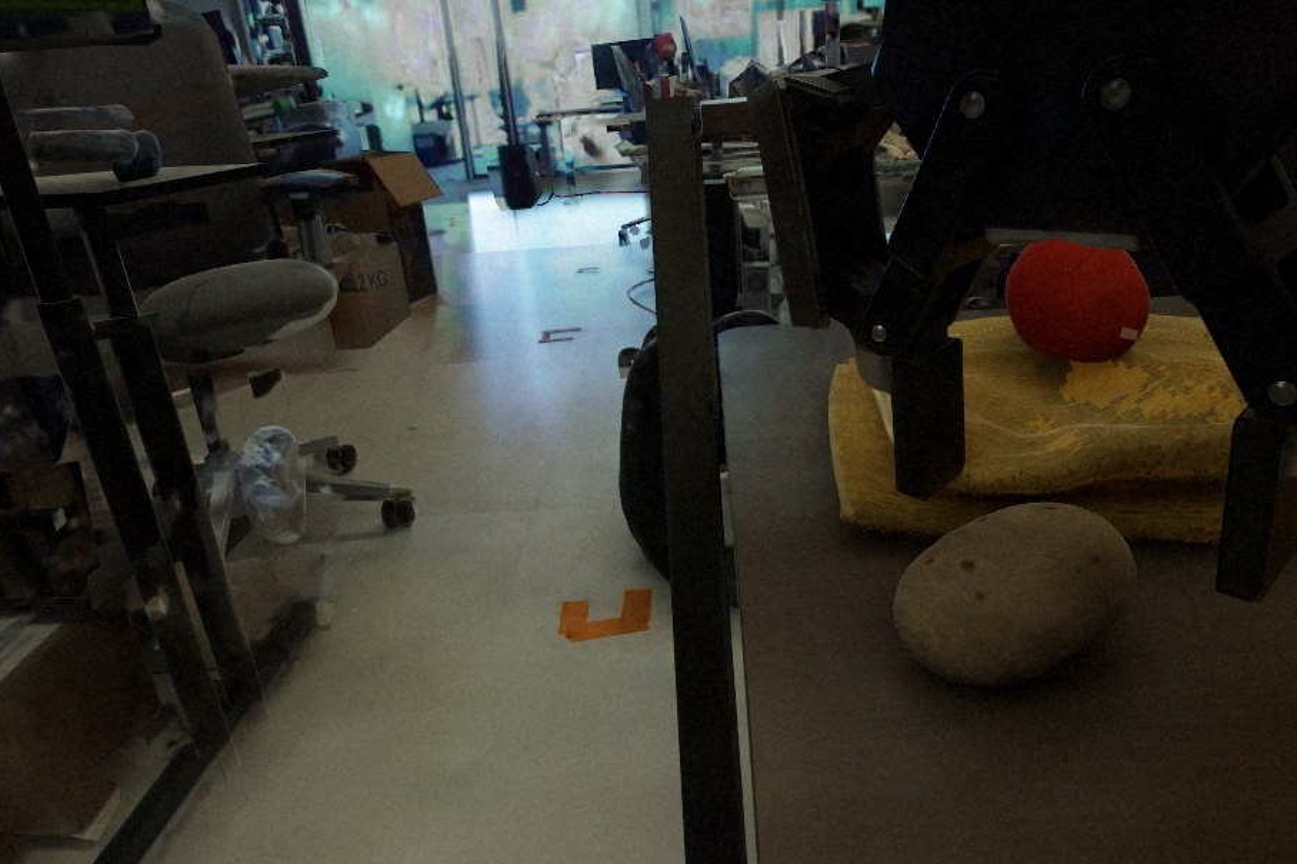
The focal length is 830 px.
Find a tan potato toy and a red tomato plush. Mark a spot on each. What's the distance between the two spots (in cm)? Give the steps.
Tan potato toy: pixel (1039, 609), depth ~ 18.3 cm
Red tomato plush: pixel (1054, 289), depth ~ 31.3 cm
Offset across the image ~ 10.7 cm
Depth offset = 31.3 - 18.3 = 13.0 cm
Straight-line distance = sqrt(offset across the image**2 + depth offset**2) = sqrt(10.7**2 + 13.0**2) = 16.8 cm
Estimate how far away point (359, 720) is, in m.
1.217
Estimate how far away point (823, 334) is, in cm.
46.9
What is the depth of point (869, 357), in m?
0.206
